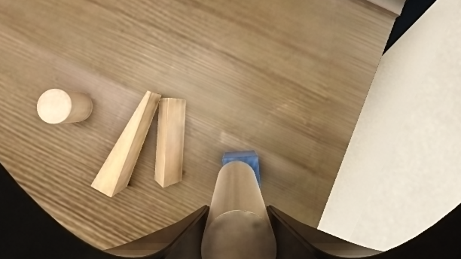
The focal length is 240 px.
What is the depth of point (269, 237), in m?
0.090
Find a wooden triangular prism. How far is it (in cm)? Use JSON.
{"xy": [166, 136], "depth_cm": 20.0}
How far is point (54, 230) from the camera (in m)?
0.022
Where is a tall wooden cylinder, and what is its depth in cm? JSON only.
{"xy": [229, 227], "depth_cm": 9.0}
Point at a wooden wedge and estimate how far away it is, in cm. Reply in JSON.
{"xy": [119, 173], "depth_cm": 19.2}
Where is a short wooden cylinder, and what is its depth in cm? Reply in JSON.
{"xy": [65, 107], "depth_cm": 19.4}
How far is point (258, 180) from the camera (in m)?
0.191
